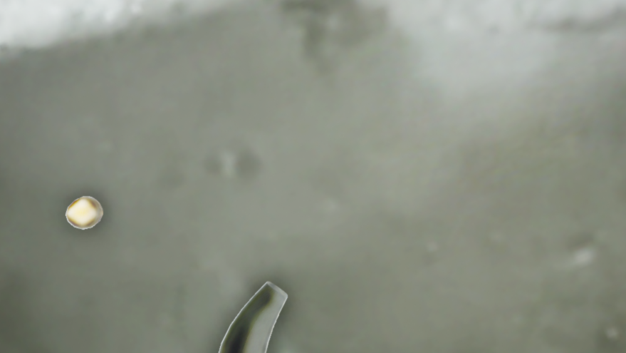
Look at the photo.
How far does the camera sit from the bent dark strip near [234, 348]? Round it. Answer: roughly 10 inches
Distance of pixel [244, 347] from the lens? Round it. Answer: roughly 10 inches
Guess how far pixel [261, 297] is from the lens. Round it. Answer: roughly 10 inches
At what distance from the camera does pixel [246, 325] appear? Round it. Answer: roughly 10 inches
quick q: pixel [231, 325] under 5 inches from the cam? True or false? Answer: false
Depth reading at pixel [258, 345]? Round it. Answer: roughly 10 inches
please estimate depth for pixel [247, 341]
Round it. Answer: roughly 10 inches
